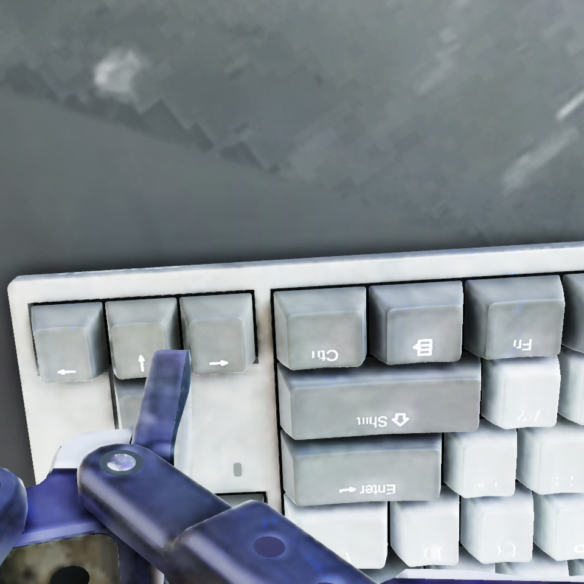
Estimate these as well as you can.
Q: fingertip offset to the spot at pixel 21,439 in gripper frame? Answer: Left: 9.9 cm, down: 5.4 cm, forward: 5.7 cm.
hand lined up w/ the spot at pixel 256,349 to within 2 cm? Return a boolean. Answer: False
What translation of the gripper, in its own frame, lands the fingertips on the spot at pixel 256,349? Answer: Left: 3.0 cm, down: 1.8 cm, forward: 4.6 cm.
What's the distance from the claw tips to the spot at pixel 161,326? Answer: 6.1 cm.
